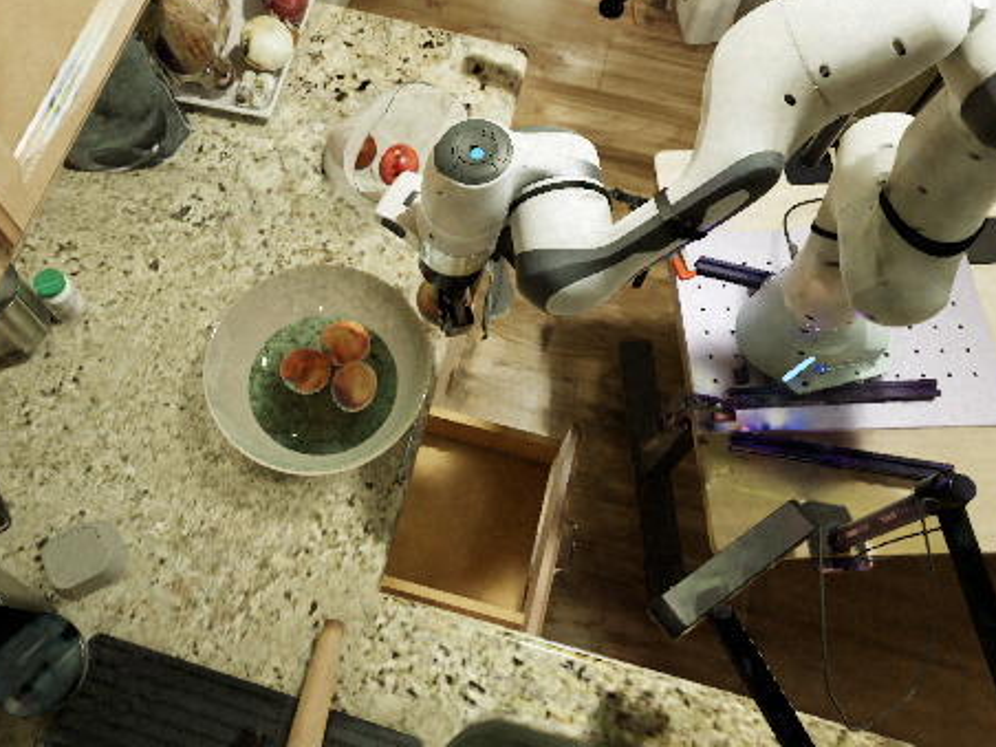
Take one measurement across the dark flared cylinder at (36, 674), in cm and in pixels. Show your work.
True size ≈ 10.9 cm
Edge pixels: (36, 613), (36, 718)
Size in the image = 718 − 613 = 105 px
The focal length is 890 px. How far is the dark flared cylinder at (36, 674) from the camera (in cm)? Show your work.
Distance from the camera = focal length × true size / size in the image = 890 × 10.9 / 105 = 92.4 cm
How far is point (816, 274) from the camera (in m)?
1.09
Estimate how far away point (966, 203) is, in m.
0.86
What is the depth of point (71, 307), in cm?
123.5
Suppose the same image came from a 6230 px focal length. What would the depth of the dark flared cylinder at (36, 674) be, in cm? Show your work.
Distance from the camera = focal length × true size / size in the image = 6230 × 10.9 / 105 = 646.7 cm
